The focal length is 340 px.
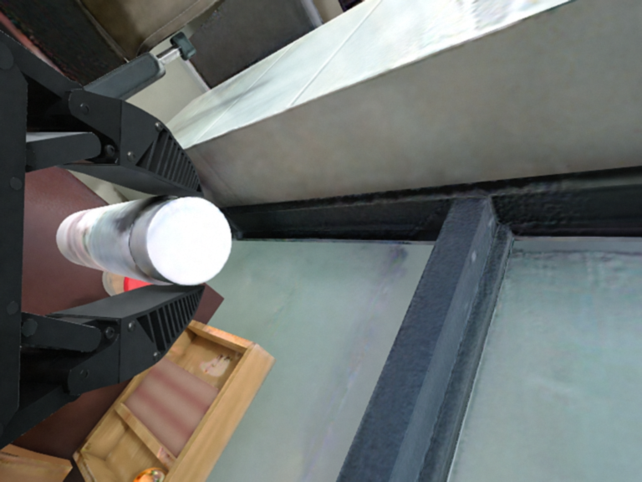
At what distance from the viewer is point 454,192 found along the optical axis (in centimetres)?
44.6

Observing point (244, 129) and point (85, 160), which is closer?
point (85, 160)

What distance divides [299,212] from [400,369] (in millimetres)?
389

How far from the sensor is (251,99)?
0.697 metres

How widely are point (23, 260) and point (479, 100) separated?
0.548 m

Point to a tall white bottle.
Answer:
(109,244)

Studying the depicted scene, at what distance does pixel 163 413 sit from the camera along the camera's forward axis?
1.375ft

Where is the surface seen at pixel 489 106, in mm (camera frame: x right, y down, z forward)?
(177, -141, 358)

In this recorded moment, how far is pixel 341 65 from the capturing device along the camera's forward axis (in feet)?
1.648

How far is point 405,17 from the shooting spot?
49.2cm

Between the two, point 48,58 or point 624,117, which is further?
point 48,58

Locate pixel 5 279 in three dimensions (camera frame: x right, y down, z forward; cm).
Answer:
(-6.1, 0.7, 6.6)

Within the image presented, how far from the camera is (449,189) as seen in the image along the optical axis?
17.89 inches

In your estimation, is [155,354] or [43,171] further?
[43,171]

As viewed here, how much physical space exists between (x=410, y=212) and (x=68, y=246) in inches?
16.03

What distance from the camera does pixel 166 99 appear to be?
126.4 centimetres

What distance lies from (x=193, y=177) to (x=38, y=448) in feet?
1.557

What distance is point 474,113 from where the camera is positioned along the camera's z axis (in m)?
0.371
